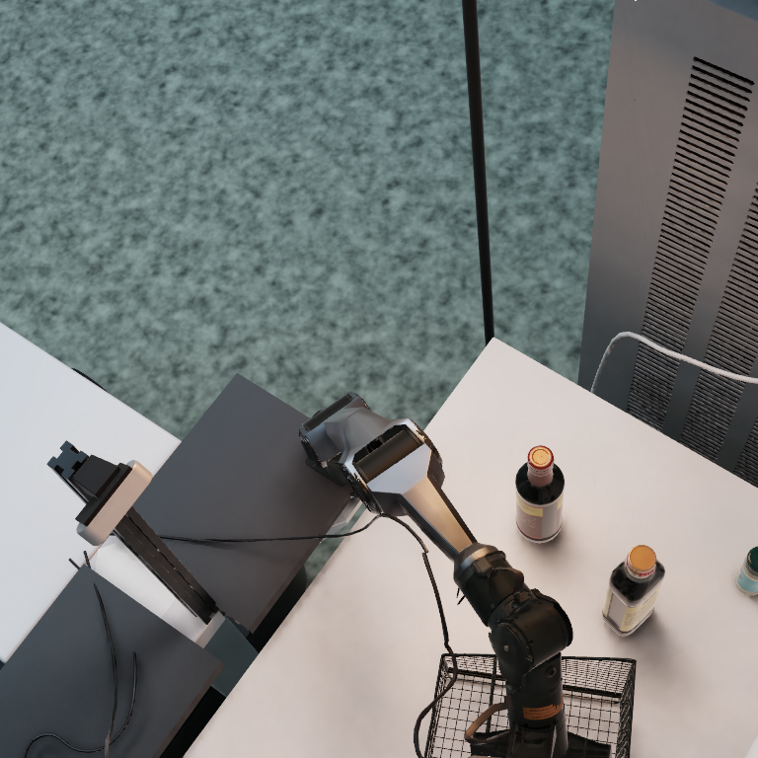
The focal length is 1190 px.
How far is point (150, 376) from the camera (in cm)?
271.2
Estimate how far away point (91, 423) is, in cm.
180.6
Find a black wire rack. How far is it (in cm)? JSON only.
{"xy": [625, 694], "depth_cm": 141.8}
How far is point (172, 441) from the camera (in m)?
1.78
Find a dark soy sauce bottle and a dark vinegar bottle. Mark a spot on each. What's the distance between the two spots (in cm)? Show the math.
Dark soy sauce bottle: at (543, 492), depth ≈ 149.7 cm
Dark vinegar bottle: at (631, 603), depth ≈ 143.1 cm
Difference across the image ≈ 16.0 cm
Depth difference = 149.7 − 143.1 = 6.6 cm
Distance = √(difference across the image² + depth difference²) = √(16.0² + 6.6²) = 17.3 cm
